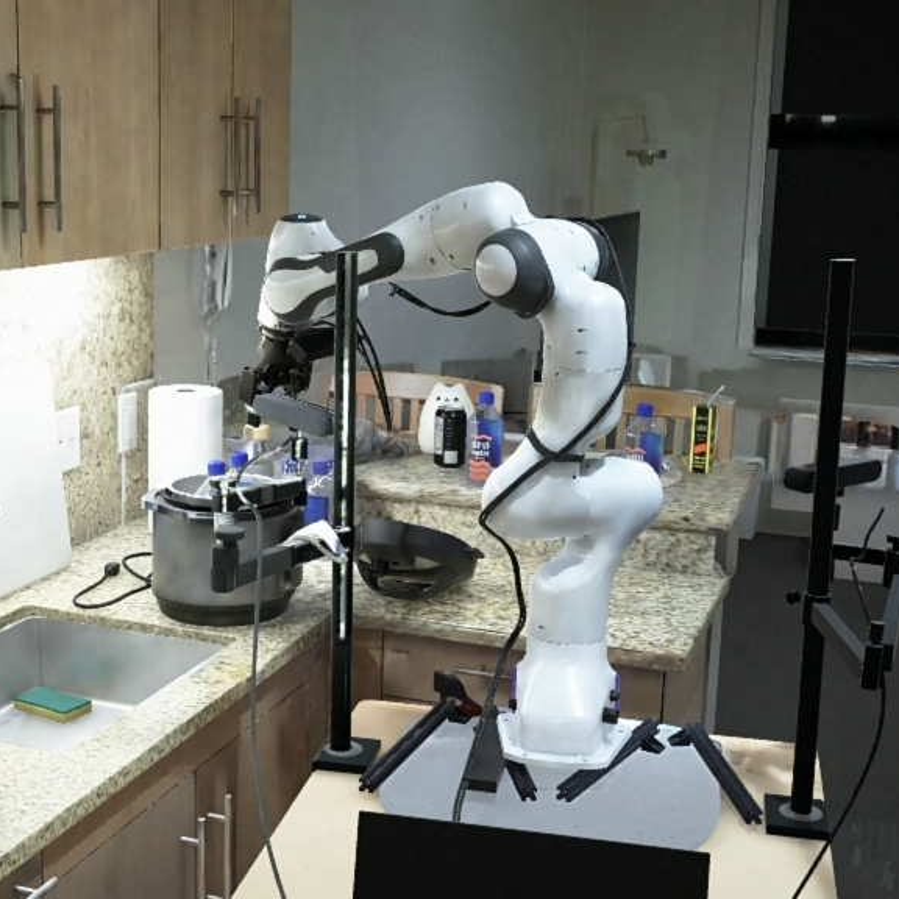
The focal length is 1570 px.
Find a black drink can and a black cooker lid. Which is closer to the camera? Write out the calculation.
Black drink can: pixel (456, 417), depth ≈ 314.1 cm
Black cooker lid: pixel (431, 562), depth ≈ 263.9 cm
Depths: 263.9 < 314.1
Closer: black cooker lid
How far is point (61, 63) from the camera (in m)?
2.25
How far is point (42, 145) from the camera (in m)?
2.22
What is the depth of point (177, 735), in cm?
208.5
